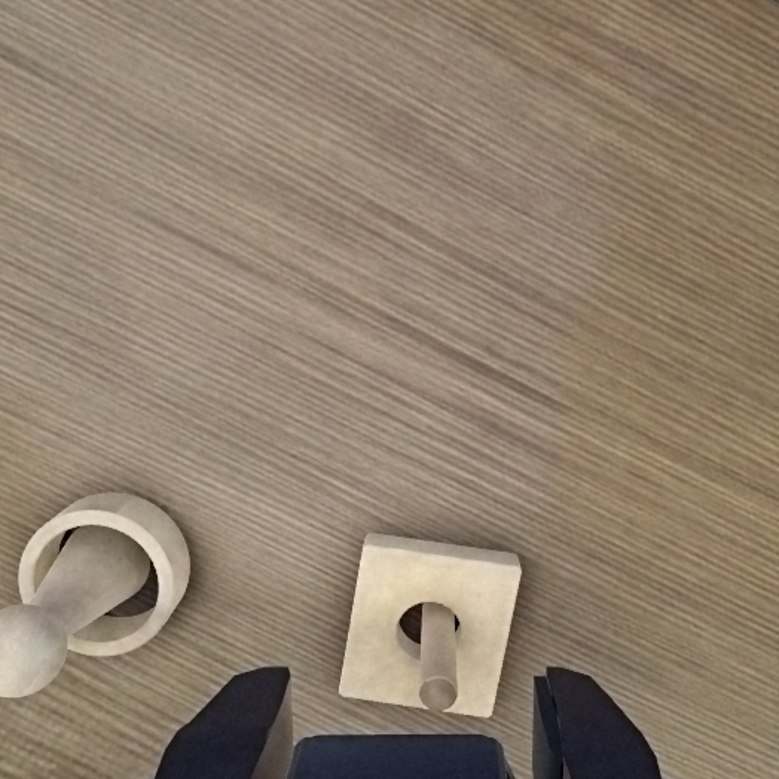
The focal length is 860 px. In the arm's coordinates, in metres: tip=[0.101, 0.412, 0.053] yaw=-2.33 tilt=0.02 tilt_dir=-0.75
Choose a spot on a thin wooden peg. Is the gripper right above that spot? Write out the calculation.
Thin wooden peg: pixel (439, 628)
Where the gripper would land: (418, 597)
Gap right in the picture ~ 0.005 m
Gap up in the picture ~ 0.002 m
Picture right, in the arm's axes = (cos(yaw), sin(yaw)) = (cos(-2.33), sin(-2.33)) = (-0.688, -0.725)
Picture up, in the arm's axes = (-sin(yaw), cos(yaw)) = (0.725, -0.688)
Move = gap right * picture right + gap up * picture up = 0.005 * (-0.688, -0.725) + 0.002 * (0.725, -0.688) = (-0.002, -0.005) m
New position = tip + move = (0.101, 0.412) + (-0.002, -0.005) = (0.099, 0.407) m
Distance to move = sqrt((-0.002)**2 + (-0.005)**2) = 0.005 m
Lined up (within 0.02 m)? 0.005 < 0.02, so yes
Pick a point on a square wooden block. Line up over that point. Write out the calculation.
Square wooden block: pixel (446, 583)
Where the gripper would land: (418, 597)
Gap right in the picture ~ 0.007 m
Gap up in the picture ~ 0.010 m
Picture right, in the arm's axes = (cos(yaw), sin(yaw)) = (cos(-2.33), sin(-2.33)) = (-0.688, -0.725)
Picture up, in the arm's axes = (-sin(yaw), cos(yaw)) = (0.725, -0.688)
Move = gap right * picture right + gap up * picture up = 0.007 * (-0.688, -0.725) + 0.010 * (0.725, -0.688) = (0.002, -0.012) m
New position = tip + move = (0.101, 0.412) + (0.002, -0.012) = (0.103, 0.400) m
Distance to move = sqrt(0.002**2 + (-0.012)**2) = 0.012 m
Lined up to begin with (within 0.02 m)? 0.012 < 0.02, so yes
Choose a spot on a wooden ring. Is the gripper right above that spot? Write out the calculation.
Wooden ring: pixel (174, 561)
Where the gripper would land: (418, 597)
Gap right in the picture ~ -0.065 m
Gap up in the picture ~ 0.016 m
Picture right, in the arm's axes = (cos(yaw), sin(yaw)) = (cos(-2.33), sin(-2.33)) = (-0.688, -0.725)
Picture up, in the arm's axes = (-sin(yaw), cos(yaw)) = (0.725, -0.688)
Move = gap right * picture right + gap up * picture up = -0.065 * (-0.688, -0.725) + 0.016 * (0.725, -0.688) = (0.056, 0.036) m
New position = tip + move = (0.101, 0.412) + (0.056, 0.036) = (0.157, 0.448) m
Distance to move = sqrt(0.056**2 + 0.036**2) = 0.067 m
Lined up (within 0.02 m)? 0.067 >= 0.02, so no
